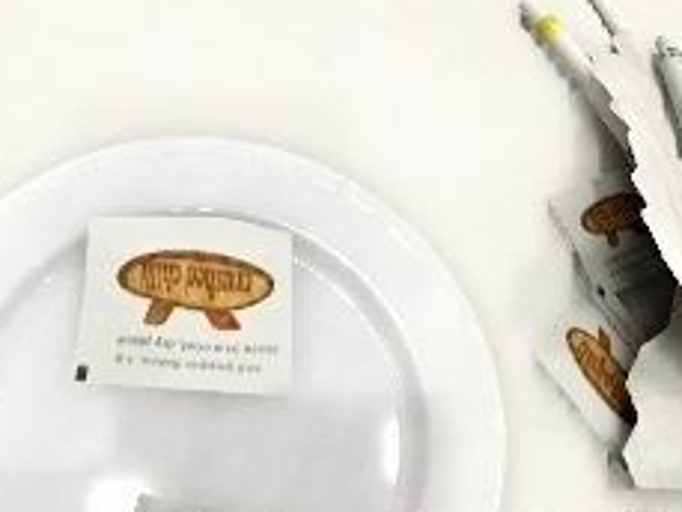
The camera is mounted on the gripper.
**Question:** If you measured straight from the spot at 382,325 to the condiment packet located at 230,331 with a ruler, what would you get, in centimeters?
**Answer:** About 4.8 cm, straight-line.

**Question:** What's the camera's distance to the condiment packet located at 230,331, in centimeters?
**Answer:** 16.4 cm.

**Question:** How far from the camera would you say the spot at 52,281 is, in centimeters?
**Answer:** Estimated at 16.2 cm.

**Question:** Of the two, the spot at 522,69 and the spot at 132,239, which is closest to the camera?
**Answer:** Looks like the spot at 132,239.

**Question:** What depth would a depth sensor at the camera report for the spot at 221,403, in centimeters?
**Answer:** The depth is 16.2 cm.

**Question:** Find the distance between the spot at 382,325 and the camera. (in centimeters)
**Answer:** Its depth is about 18.1 cm.

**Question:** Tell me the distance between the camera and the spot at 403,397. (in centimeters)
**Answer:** Close to 17.6 cm.

